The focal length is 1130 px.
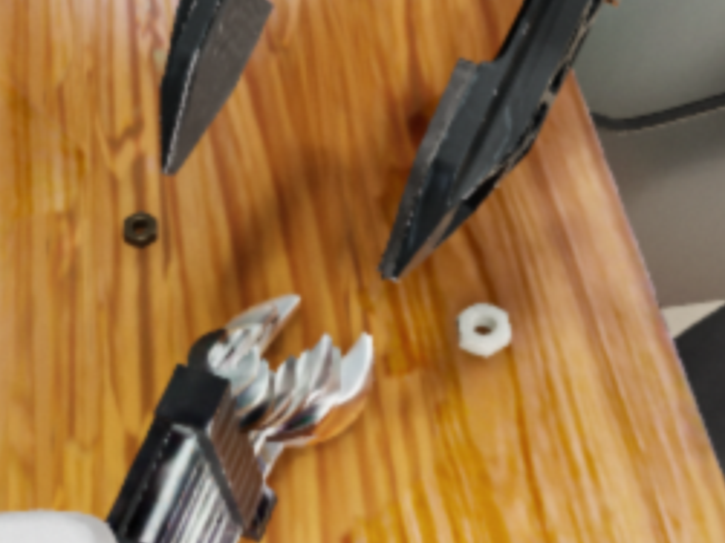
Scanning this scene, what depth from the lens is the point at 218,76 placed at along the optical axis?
304mm

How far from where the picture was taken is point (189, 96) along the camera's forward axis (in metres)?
0.295

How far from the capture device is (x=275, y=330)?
0.375 meters

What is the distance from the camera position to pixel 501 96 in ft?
0.899

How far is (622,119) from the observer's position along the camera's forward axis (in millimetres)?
1034
